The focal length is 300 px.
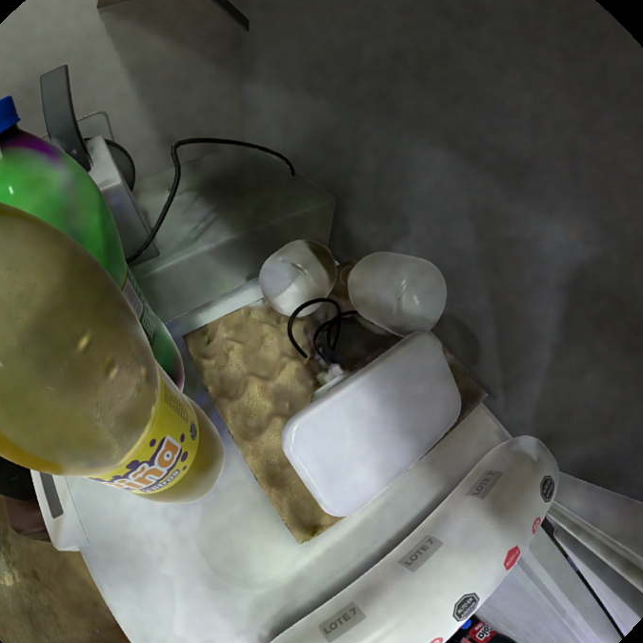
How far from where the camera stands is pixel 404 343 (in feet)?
0.86

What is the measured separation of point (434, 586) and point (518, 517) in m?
0.10

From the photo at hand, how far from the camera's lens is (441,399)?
0.883 feet

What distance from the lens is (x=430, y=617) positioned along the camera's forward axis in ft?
0.44

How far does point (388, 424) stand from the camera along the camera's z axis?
0.24 m

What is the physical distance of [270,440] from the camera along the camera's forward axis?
0.28m

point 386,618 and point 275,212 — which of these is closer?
point 386,618

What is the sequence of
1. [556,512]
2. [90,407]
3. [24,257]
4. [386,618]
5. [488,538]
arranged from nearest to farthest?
[24,257], [90,407], [386,618], [488,538], [556,512]

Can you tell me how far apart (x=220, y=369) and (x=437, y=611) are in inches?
12.93

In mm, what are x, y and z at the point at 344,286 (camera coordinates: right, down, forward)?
(32, -49, 420)

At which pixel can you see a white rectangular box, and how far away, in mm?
(391, 414), 245 mm

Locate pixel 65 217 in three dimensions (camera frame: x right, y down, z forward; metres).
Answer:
(-0.136, -0.058, 0.113)

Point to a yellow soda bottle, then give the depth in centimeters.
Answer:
(50, 311), 6.3 centimeters

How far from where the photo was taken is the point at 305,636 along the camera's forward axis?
0.14 metres

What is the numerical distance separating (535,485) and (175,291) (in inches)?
17.33

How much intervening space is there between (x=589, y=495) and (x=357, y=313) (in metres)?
0.33

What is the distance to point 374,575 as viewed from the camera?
188mm

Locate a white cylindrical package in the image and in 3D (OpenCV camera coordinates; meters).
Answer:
(364, 637), at (0.034, 0.225, 0.128)

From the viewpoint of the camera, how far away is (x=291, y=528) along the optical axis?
23.5 centimetres

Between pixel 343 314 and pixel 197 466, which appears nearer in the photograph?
pixel 197 466
